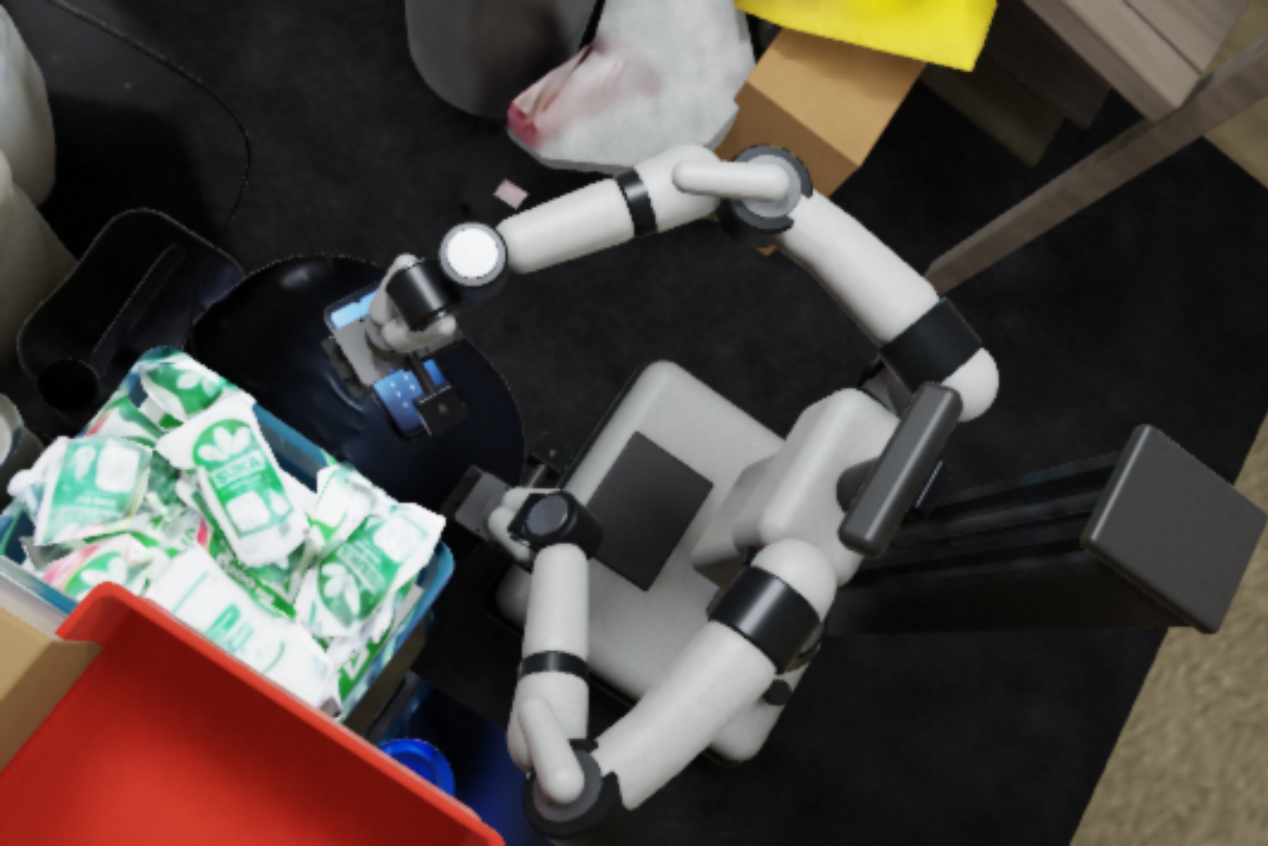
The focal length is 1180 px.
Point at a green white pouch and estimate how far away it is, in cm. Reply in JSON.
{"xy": [82, 470], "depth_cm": 103.7}
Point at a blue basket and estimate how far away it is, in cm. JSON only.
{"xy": [439, 577], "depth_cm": 114.4}
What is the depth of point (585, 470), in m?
1.808
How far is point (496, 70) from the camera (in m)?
1.862
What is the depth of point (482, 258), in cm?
107.6
